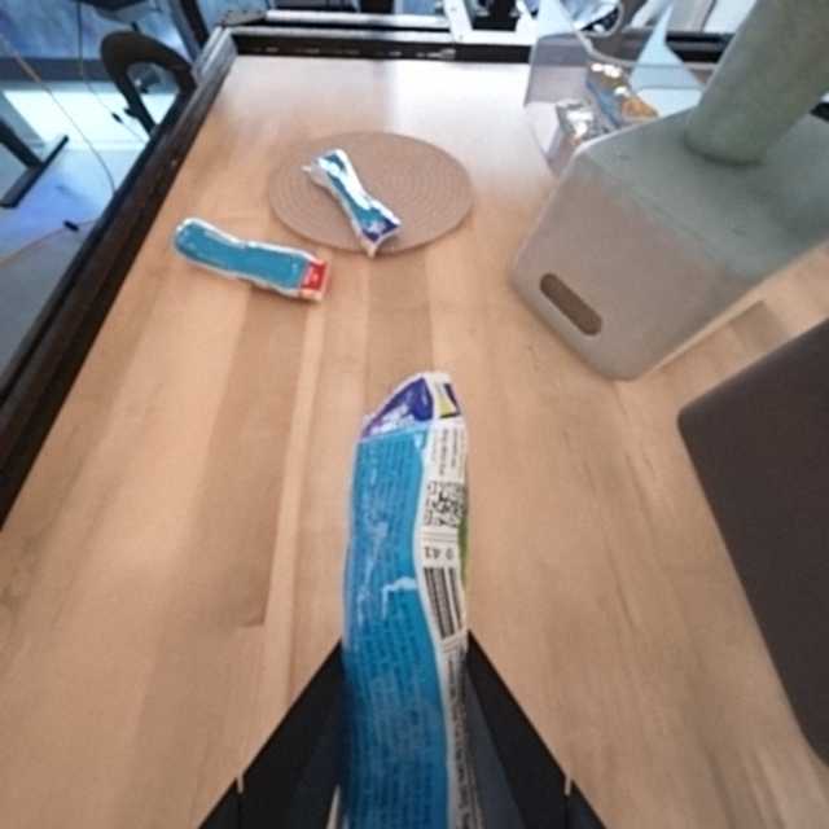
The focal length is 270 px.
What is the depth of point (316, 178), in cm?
25.0
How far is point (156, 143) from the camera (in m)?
0.262
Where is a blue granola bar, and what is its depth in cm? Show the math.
Pixel: (393, 485)
Edges: (341, 600), (467, 600)
Size in the image = 467 - 341 = 126 px
True size: about 3.2 cm
Depth = focal length * true size / size in the image = 270 * 3.2 / 126 = 6.9 cm
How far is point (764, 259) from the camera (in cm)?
12.1
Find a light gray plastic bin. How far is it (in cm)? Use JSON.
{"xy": [750, 226], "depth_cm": 13.0}
